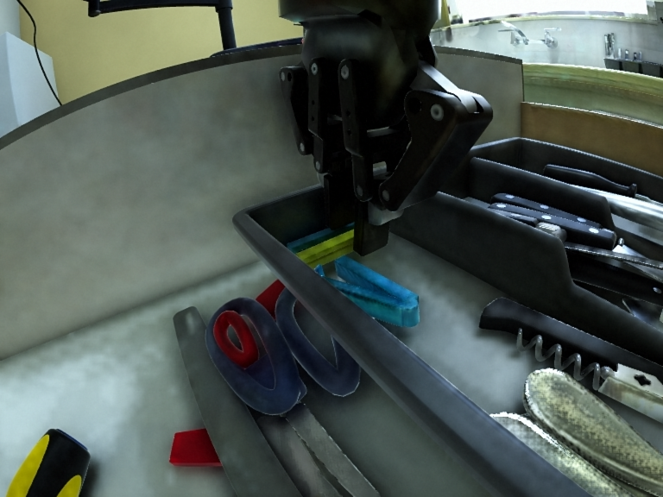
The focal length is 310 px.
For the black corkscrew at pixel (640,379) versus the surface at (527,141), closer to the camera is the black corkscrew at pixel (640,379).
For the surface at (170,412) versus the surface at (120,496), closer to the camera is the surface at (120,496).
For the surface at (75,378) versus the spoon at pixel (547,408), closer to the camera is the spoon at pixel (547,408).
For the surface at (452,112) versus the surface at (287,152), closer to the camera is the surface at (452,112).
The picture puts the surface at (639,124) at a depth of 18.7cm.
The vector from the spoon at pixel (547,408) to the black corkscrew at pixel (640,379) has a length of 4.8cm.
